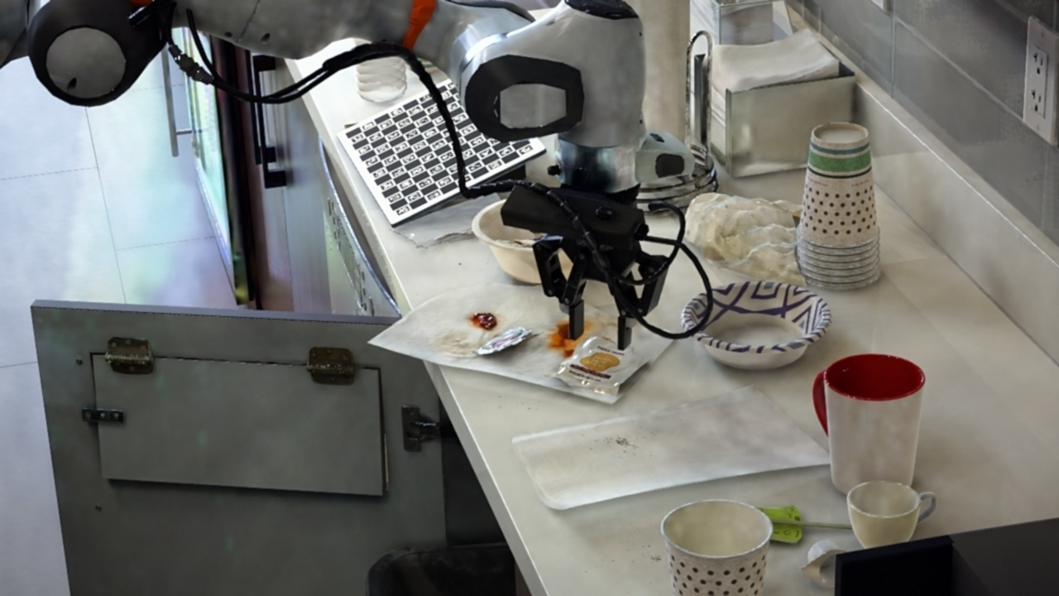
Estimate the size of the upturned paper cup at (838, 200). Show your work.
Real size ~ 13.5 cm
Edges: (838, 122), (838, 248)
Size in the image = 248 - 122 = 126 px
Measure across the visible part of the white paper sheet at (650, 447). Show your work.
Real size ~ 26.3 cm
Edges: (526, 469), (793, 423)
Size in the image = sqrt((793 - 526)**2 + (469 - 423)**2) = 271 px
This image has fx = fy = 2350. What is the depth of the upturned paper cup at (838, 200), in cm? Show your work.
Depth = focal length * real size / size in the image = 2350 * 13.5 / 126 = 251.8 cm
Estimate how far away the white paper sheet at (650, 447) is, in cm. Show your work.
Depth = focal length * real size / size in the image = 2350 * 26.3 / 271 = 228.1 cm
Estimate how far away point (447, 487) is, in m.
2.644
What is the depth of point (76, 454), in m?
2.719
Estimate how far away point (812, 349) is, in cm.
238.3
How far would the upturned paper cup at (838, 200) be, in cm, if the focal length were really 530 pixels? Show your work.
Depth = focal length * real size / size in the image = 530 * 13.5 / 126 = 56.8 cm
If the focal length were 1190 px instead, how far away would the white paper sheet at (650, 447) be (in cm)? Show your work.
Depth = focal length * real size / size in the image = 1190 * 26.3 / 271 = 115.5 cm
